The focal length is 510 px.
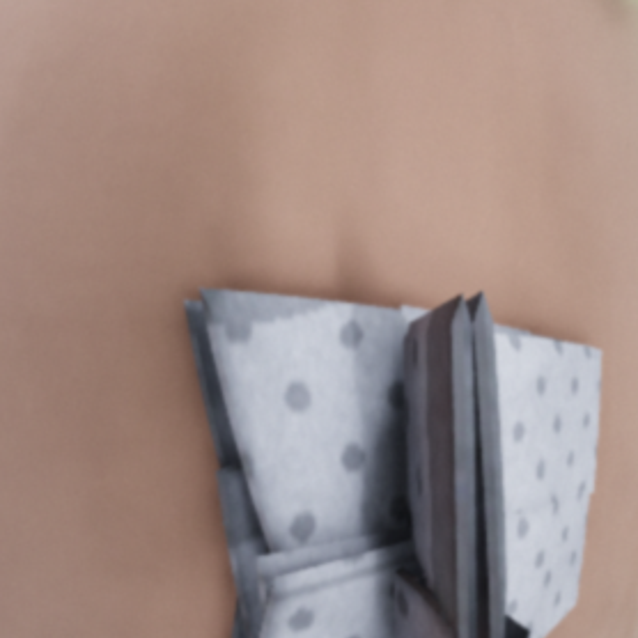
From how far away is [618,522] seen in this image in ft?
0.94

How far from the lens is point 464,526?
91 mm

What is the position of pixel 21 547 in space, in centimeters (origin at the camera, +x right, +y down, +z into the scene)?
(-8.4, 5.4, 11.5)

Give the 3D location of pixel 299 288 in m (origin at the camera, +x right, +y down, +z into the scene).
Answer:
(-0.006, -0.010, 0.167)

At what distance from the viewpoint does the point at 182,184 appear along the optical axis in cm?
14.7

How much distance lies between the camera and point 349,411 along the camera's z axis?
0.15 m

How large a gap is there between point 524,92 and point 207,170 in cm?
17.6

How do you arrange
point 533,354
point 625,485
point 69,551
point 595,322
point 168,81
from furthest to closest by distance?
point 625,485
point 595,322
point 533,354
point 168,81
point 69,551

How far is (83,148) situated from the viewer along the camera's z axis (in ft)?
0.43

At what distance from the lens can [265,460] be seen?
132 mm

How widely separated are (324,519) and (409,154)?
137mm

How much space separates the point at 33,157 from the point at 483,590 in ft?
0.51

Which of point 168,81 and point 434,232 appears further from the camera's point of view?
point 434,232

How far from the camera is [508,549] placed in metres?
0.17

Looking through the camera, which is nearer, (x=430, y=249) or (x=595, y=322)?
(x=430, y=249)

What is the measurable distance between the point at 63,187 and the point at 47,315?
0.03m

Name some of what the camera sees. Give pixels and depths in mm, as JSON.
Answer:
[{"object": "grey spotted cloth", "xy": [356, 524], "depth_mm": 145}]

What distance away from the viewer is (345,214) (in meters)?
0.18
